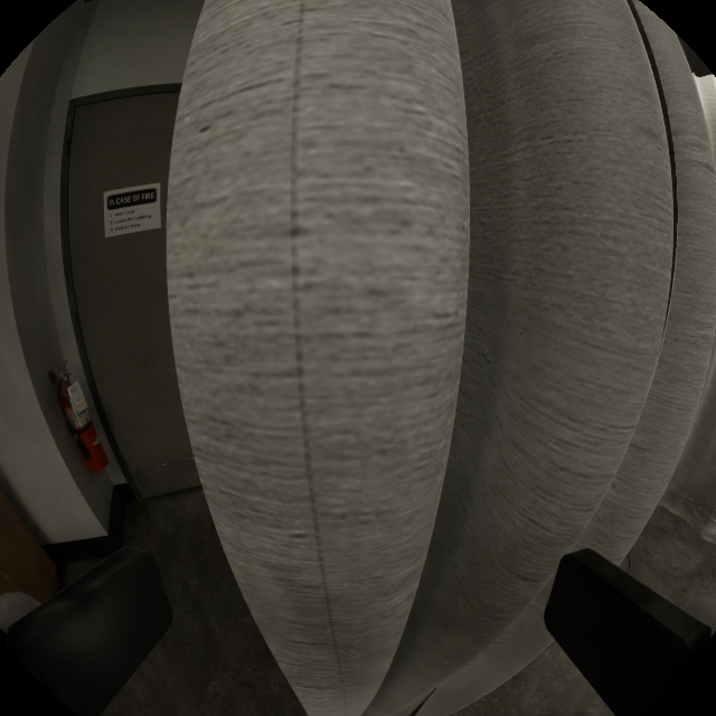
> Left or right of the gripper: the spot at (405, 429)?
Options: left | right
right
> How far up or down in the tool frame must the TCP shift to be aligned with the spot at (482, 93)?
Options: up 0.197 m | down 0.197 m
up 0.197 m
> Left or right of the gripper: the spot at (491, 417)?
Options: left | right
right
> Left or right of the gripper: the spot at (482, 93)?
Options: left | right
right
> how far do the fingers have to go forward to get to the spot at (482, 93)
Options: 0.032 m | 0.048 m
0.048 m
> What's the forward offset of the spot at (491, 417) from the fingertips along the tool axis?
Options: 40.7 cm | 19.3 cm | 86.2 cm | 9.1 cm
9.1 cm
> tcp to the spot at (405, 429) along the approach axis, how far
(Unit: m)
0.011 m
